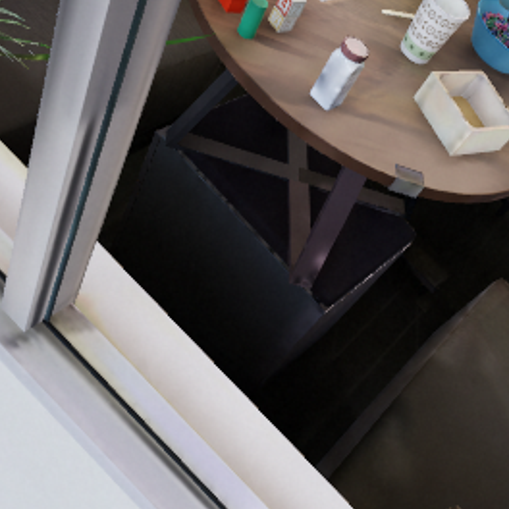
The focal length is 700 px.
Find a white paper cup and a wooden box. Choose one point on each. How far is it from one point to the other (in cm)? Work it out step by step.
White paper cup: at (428, 18), depth ≈ 120.7 cm
Wooden box: at (455, 120), depth ≈ 115.9 cm
Difference in the image plane ≈ 19.4 cm
Depth difference = 120.7 - 115.9 = 4.8 cm
Distance = √(difference in the image plane² + depth difference²) = √(19.4² + 4.8²) = 20.0 cm
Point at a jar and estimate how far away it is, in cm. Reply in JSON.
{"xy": [324, 87], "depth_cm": 107.4}
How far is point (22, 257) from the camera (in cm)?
78.2
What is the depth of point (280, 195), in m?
1.566
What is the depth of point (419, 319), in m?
2.483
